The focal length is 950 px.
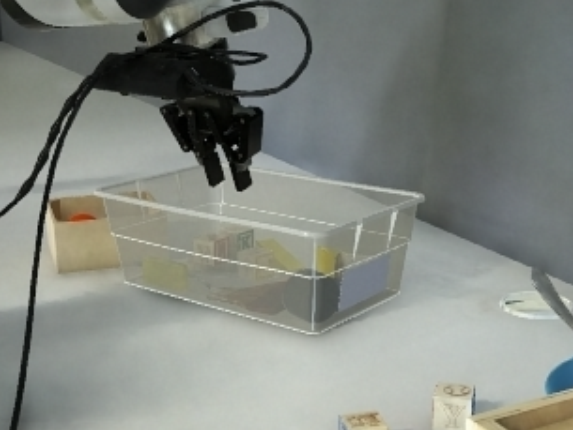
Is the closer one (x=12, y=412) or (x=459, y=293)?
(x=12, y=412)

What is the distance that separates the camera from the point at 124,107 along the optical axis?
8.098 feet

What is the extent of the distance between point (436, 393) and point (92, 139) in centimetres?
141.6

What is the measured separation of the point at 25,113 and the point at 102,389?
65.51 inches

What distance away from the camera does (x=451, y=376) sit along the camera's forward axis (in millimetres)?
840

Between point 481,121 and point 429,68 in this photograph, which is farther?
point 429,68

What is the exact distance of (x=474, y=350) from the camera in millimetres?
896

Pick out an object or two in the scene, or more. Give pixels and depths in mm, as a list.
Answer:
- clear plastic bin [357,260]: 957 mm
- letter block [446,417]: 733 mm
- spoon [549,297]: 726 mm

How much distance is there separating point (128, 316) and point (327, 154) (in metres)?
0.682

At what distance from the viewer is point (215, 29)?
3.264ft

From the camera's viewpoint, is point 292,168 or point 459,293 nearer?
point 459,293

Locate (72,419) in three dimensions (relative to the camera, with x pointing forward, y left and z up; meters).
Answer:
(0.781, 0.171, -0.165)

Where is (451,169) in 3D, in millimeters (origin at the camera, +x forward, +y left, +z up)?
(1274, -225, 61)

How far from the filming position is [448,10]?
4.065 feet

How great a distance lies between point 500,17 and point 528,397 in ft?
1.732

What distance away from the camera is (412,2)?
4.318ft

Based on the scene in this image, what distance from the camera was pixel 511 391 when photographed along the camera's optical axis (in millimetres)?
807

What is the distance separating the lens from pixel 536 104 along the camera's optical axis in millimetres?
1095
